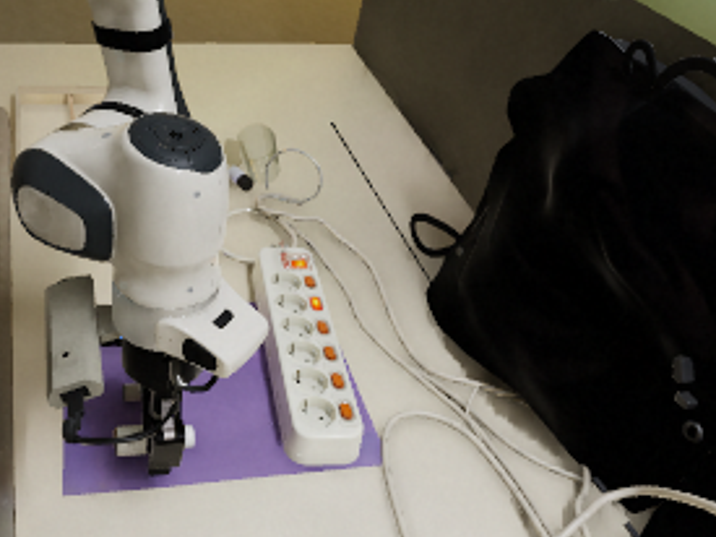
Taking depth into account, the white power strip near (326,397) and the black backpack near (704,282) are 14 inches apart.
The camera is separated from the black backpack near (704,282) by 27 inches.
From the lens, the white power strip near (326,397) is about 31 inches away.
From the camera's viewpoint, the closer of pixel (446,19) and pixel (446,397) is pixel (446,397).
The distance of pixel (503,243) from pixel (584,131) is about 6 inches.
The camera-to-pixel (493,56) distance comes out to 47 inches.
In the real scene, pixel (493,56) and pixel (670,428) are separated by 25 inches, point to point.
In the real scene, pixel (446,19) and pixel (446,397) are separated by 29 inches, point to point.
